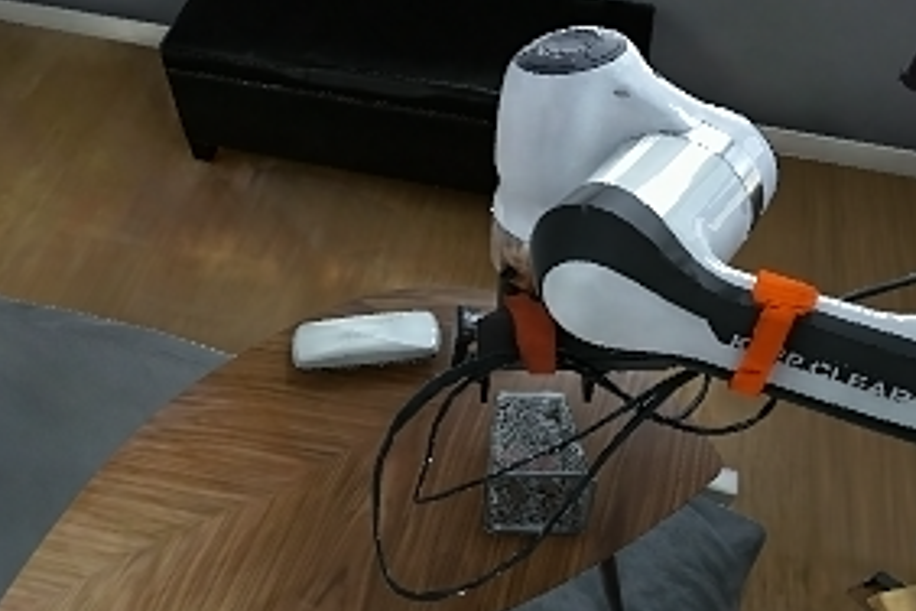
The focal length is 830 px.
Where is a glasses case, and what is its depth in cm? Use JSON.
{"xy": [342, 336], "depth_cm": 91.5}
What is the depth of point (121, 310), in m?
2.174
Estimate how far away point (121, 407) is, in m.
1.458
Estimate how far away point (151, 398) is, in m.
1.469
